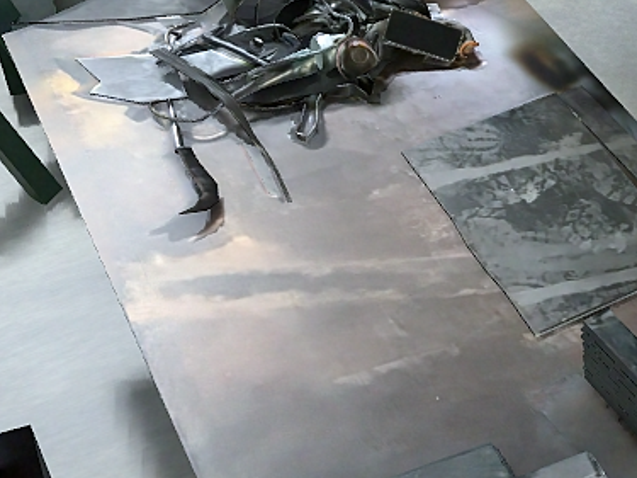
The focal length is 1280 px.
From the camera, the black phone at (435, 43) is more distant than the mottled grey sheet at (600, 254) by 0.36 m.
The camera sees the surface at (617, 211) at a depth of 2.27 m.
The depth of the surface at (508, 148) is 2.39 m.
